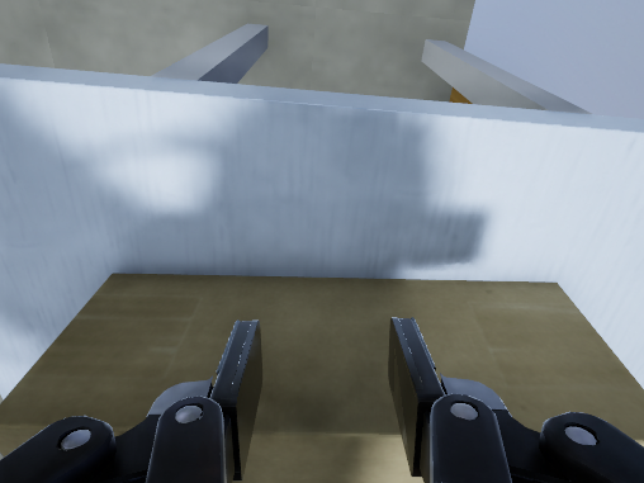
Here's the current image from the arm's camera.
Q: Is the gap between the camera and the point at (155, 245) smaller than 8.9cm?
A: Nope
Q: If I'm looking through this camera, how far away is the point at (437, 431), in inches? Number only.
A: 2.9
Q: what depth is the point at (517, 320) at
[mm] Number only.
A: 178
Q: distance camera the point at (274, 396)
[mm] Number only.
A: 141
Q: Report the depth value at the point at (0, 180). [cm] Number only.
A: 18.1
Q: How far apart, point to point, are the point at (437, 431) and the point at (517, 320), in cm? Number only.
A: 12.3
